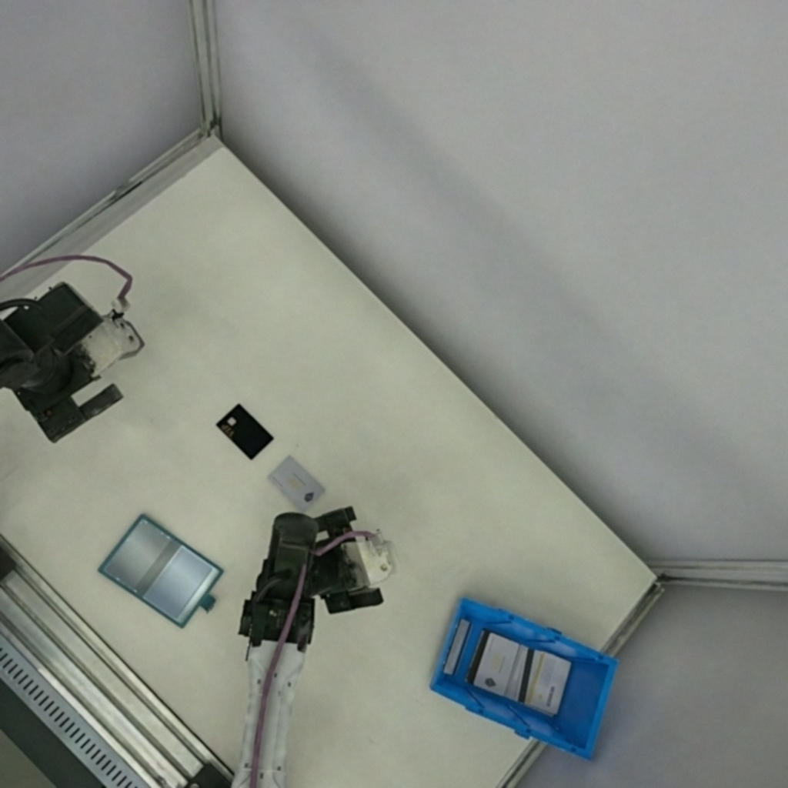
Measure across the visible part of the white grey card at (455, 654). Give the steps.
Actual size ≈ 8.5 cm
Edge pixels: (449, 674), (467, 621)
Apparent size = √((467 - 449)² + (674 - 621)²) = 56 px
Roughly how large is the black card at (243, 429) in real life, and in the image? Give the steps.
Actual size ≈ 8.5 cm
Edge pixels: (227, 413), (263, 449)
Apparent size = √((263 - 227)² + (449 - 413)²) = 51 px
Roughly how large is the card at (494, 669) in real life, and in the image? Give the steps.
Actual size ≈ 8.5 cm
Edge pixels: (488, 690), (505, 638)
Apparent size = √((505 - 488)² + (690 - 638)²) = 55 px
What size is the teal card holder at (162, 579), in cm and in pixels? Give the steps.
Actual size ≈ 18.3 cm
Edge pixels: (119, 541), (213, 607)
Apparent size = √((213 - 119)² + (607 - 541)²) = 115 px
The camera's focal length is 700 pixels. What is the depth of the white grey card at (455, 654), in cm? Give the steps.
Depth = focal length × actual size / apparent size = 700 × 8.5 / 56 = 106.2 cm
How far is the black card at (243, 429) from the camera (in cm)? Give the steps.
Depth = focal length × actual size / apparent size = 700 × 8.5 / 51 = 116.7 cm
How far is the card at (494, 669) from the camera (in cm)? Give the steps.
Depth = focal length × actual size / apparent size = 700 × 8.5 / 55 = 108.2 cm
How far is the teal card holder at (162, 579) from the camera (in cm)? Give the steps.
Depth = focal length × actual size / apparent size = 700 × 18.3 / 115 = 111.4 cm
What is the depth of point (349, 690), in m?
1.109
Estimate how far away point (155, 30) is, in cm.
103.8
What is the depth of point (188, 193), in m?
1.243
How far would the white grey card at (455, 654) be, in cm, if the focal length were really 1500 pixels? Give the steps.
Depth = focal length × actual size / apparent size = 1500 × 8.5 / 56 = 227.7 cm
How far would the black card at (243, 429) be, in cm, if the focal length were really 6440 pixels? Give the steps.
Depth = focal length × actual size / apparent size = 6440 × 8.5 / 51 = 1073.3 cm
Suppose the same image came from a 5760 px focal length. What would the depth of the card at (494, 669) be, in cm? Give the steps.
Depth = focal length × actual size / apparent size = 5760 × 8.5 / 55 = 890.2 cm
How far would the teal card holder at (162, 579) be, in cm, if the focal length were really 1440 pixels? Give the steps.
Depth = focal length × actual size / apparent size = 1440 × 18.3 / 115 = 229.1 cm
